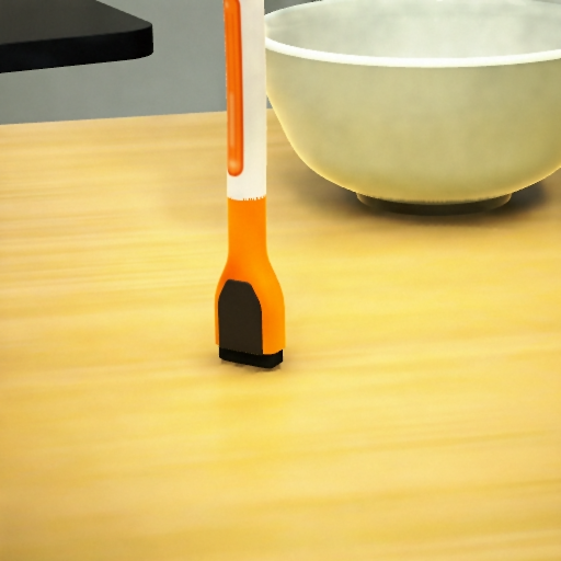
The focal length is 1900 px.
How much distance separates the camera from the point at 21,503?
1.417ft

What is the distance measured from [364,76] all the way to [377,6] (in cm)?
11.5

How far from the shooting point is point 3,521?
1.388 ft

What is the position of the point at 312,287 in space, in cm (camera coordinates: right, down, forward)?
(1.0, 0.2, 57.9)

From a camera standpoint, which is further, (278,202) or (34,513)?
(278,202)

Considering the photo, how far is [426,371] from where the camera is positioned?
0.508 meters

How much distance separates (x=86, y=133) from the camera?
77.7 centimetres

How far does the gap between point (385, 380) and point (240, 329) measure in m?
0.041

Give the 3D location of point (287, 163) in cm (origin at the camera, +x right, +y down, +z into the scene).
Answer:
(0.3, -4.5, 72.3)

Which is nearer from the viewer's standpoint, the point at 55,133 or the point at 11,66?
the point at 55,133

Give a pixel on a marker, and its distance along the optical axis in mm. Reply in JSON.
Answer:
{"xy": [238, 55], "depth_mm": 486}

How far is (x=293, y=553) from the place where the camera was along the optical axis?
0.405 metres

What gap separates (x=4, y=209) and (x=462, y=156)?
0.165 m

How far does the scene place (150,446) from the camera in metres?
0.462

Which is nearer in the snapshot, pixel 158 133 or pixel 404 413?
pixel 404 413

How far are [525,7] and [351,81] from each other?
0.123 m

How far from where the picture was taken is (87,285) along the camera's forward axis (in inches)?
23.00

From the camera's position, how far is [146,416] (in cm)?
48.1
